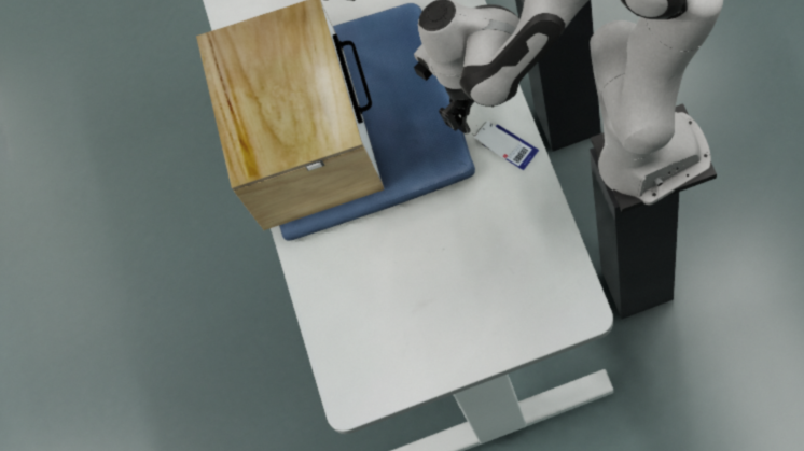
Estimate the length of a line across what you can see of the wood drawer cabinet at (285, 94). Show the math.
Physical size ≈ 40.1 cm
Endpoints: (260, 15), (323, 209)
Size in pixels = √((323 − 260)² + (209 − 15)²) = 204 px
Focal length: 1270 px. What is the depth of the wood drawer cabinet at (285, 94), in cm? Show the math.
Depth = focal length × physical size ÷ size in pixels = 1270 × 40.1 ÷ 204 = 249.6 cm
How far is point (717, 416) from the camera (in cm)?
305.0
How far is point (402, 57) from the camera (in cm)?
266.0
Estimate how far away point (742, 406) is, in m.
3.06
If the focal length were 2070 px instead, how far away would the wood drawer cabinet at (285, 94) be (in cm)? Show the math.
Depth = focal length × physical size ÷ size in pixels = 2070 × 40.1 ÷ 204 = 406.9 cm
